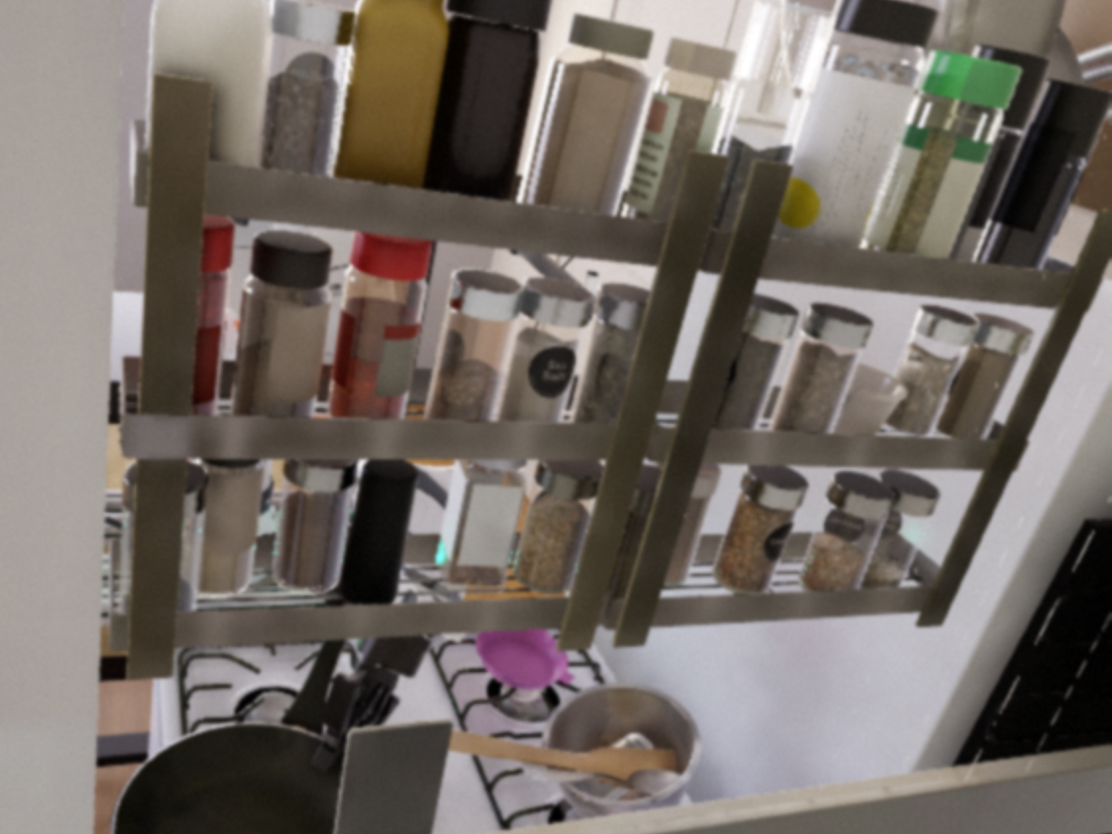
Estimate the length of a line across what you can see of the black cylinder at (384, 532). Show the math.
Real size: about 3.5 cm
Endpoints: (350, 526), (407, 537)
Size in the image = sqrt((407 - 350)^2 + (537 - 526)^2) = 58 px
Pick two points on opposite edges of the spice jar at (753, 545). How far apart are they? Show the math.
Real size: about 4.4 cm
Endpoints: (724, 535), (782, 555)
Size in the image = sqrt((782 - 724)^2 + (555 - 535)^2) = 61 px
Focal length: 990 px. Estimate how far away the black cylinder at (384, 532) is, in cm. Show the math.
Depth = focal length * real size / size in the image = 990 * 3.5 / 58 = 59.7 cm
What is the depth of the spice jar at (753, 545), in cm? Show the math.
Depth = focal length * real size / size in the image = 990 * 4.4 / 61 = 71.4 cm
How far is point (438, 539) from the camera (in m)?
0.69
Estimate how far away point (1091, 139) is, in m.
0.64
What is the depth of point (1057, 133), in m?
0.64
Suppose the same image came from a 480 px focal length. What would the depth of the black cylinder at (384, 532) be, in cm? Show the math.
Depth = focal length * real size / size in the image = 480 * 3.5 / 58 = 29.0 cm
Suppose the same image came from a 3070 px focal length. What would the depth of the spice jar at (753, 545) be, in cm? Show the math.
Depth = focal length * real size / size in the image = 3070 * 4.4 / 61 = 221.4 cm
